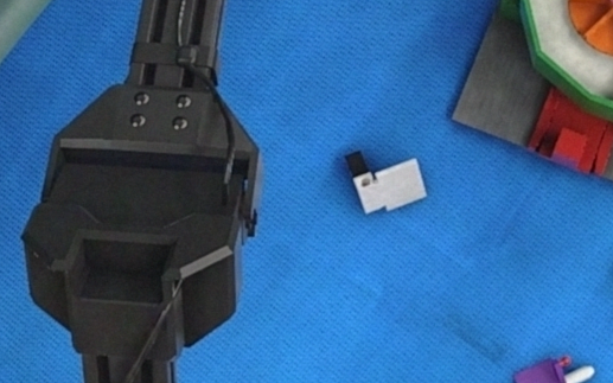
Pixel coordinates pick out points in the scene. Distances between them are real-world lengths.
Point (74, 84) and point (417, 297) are 287 millimeters apart.
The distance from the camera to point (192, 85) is 744 millimeters.
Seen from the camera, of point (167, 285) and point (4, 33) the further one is point (4, 33).
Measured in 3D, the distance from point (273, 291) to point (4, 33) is 267 millimeters.
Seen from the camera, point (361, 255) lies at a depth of 1036 millimeters.
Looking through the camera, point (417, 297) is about 1028 millimeters away.
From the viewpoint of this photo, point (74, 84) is 1075 millimeters away.
